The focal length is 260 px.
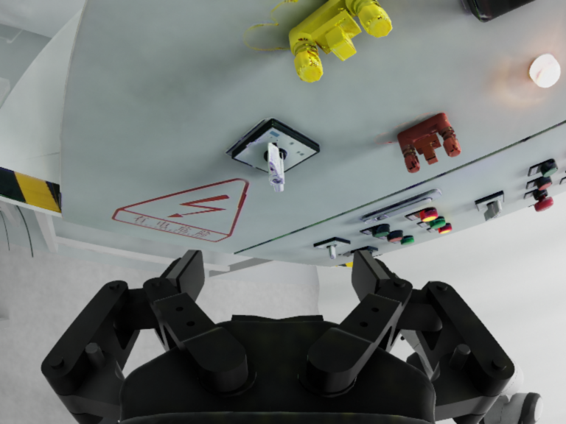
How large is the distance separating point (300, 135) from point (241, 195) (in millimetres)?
115

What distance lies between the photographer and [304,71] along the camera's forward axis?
0.10m

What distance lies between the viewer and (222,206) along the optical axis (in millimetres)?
305

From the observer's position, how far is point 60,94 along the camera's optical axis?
0.35 metres

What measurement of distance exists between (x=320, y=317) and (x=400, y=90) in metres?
0.15

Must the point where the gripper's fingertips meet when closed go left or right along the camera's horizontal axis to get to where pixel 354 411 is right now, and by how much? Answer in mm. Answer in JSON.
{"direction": "right", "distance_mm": 19}

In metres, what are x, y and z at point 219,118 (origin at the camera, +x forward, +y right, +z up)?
(0.168, -0.043, 0.064)

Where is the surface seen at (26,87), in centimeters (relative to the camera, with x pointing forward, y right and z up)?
(29.0, -48.9, 23.8)

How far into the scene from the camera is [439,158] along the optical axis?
0.744ft

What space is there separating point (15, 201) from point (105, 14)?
1.280ft

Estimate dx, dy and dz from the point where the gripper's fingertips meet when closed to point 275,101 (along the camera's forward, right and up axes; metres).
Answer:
(0.007, -0.002, 0.100)

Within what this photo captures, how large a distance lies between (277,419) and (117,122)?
0.20m

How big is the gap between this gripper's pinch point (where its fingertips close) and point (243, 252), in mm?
383

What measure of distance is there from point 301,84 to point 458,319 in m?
0.14

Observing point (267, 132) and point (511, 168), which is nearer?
point (267, 132)

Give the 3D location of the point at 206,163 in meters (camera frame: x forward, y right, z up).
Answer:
(0.218, -0.066, 0.042)

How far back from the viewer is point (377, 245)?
54.5 centimetres

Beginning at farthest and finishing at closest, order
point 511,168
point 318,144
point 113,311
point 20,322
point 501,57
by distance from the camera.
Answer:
point 20,322
point 511,168
point 318,144
point 501,57
point 113,311

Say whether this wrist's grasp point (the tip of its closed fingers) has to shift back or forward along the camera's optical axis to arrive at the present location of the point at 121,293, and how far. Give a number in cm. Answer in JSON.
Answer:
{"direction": "back", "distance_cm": 6.3}

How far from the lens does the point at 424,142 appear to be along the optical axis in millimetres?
172

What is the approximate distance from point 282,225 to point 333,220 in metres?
0.07

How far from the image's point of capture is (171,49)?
0.368 feet

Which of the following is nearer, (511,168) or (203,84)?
(203,84)

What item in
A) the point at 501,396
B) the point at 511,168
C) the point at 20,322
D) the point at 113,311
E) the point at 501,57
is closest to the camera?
the point at 113,311

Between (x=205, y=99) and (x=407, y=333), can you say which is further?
(x=407, y=333)

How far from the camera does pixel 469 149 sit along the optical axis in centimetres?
21.0

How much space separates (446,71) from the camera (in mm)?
128
